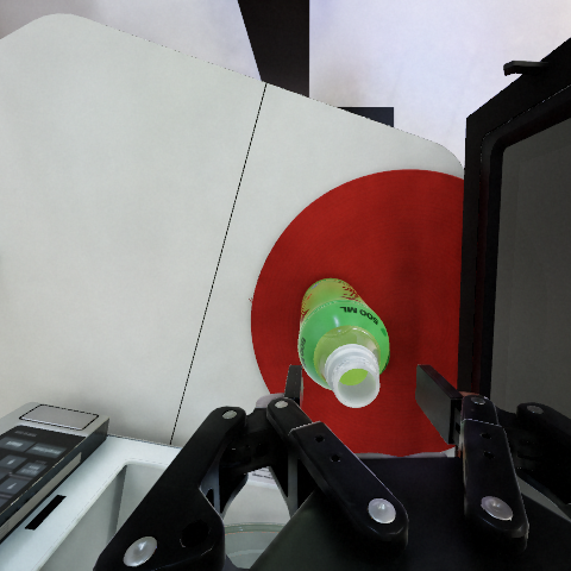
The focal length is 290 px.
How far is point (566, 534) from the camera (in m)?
0.065
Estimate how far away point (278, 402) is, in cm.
11.3
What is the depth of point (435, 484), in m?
0.078
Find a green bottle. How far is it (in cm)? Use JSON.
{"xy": [346, 331], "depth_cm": 19.0}
